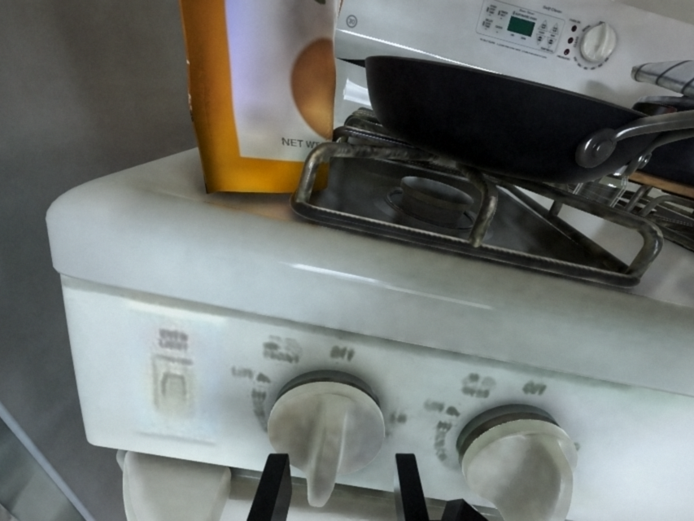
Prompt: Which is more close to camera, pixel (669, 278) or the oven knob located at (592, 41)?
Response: Of pixel (669, 278) and the oven knob located at (592, 41), the lower depth value goes to pixel (669, 278).

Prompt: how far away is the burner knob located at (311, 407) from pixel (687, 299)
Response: The segment joining pixel (687, 299) and the burner knob located at (311, 407) has a length of 241 millimetres.

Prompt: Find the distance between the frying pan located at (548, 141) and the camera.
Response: The z-distance from the camera to the frying pan located at (548, 141) is 135 millimetres.

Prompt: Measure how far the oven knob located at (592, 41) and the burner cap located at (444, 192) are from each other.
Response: The oven knob located at (592, 41) and the burner cap located at (444, 192) are 515 millimetres apart.

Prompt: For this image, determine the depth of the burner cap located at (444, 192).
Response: The depth of the burner cap located at (444, 192) is 227 millimetres.

